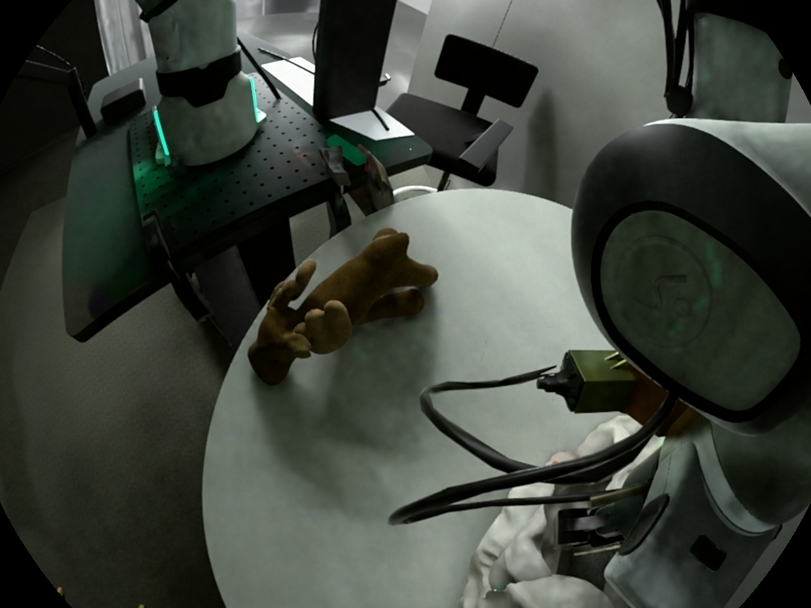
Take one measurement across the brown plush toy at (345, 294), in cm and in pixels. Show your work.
Physical size ≈ 15.9 cm
Edge pixels: (253, 341), (414, 260)
Apparent size = √((414 − 253)² + (341 − 260)²) = 180 px
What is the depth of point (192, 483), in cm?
96.4
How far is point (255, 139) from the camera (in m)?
0.390
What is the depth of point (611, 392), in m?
0.148
